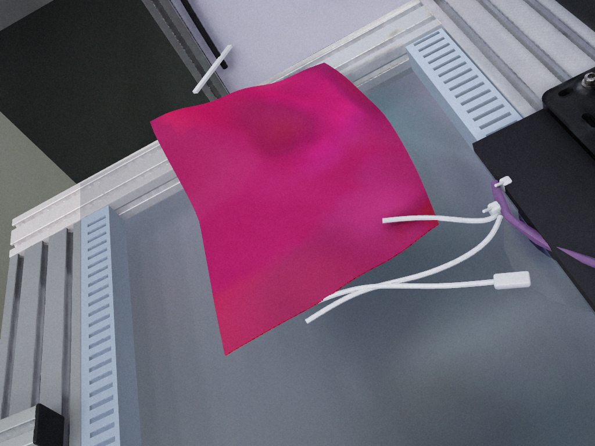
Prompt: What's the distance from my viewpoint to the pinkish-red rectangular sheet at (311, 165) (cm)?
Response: 48.6 cm

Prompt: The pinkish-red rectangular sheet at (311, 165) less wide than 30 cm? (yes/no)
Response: Yes

